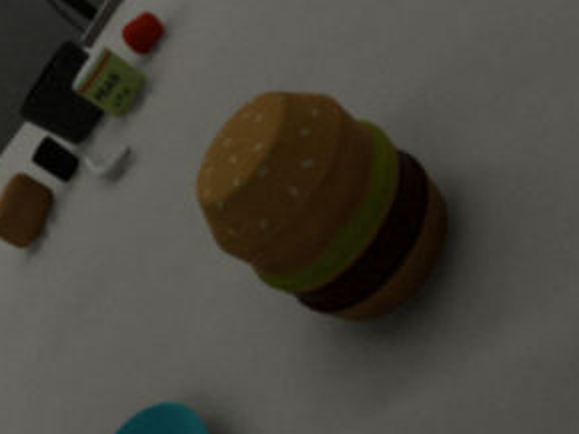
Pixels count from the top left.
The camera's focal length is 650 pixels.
Range to the spot at pixel (379, 103)? Use mm.
241 millimeters
How much distance separates the camera from the toy loaf at (17, 223)? Use mm.
544 millimeters
Give me the depth of the toy burger at (323, 209). Use mm.
152 millimeters
